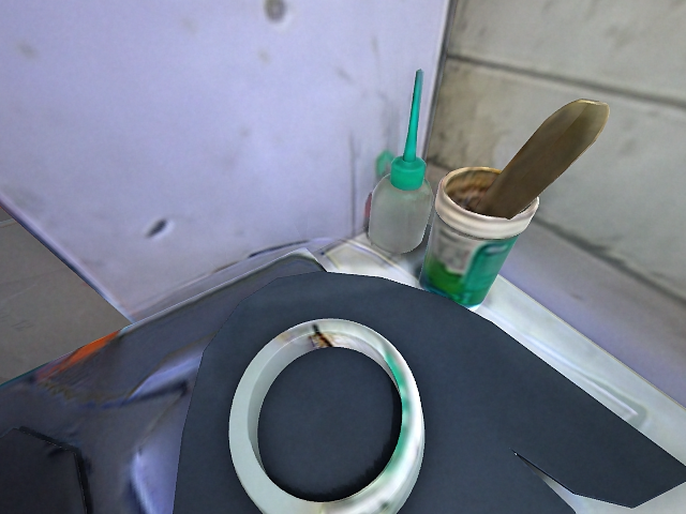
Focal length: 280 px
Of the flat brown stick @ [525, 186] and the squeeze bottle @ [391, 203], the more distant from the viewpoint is the squeeze bottle.
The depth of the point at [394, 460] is 11.4 cm.
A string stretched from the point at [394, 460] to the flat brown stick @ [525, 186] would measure 12.2 cm.
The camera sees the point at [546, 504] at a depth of 11.2 cm.
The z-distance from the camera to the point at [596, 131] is 8.3 cm.
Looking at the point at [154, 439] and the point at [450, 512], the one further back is the point at [154, 439].
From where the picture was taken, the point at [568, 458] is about 12.1 cm away.
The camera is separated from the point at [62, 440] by 13.7 cm.
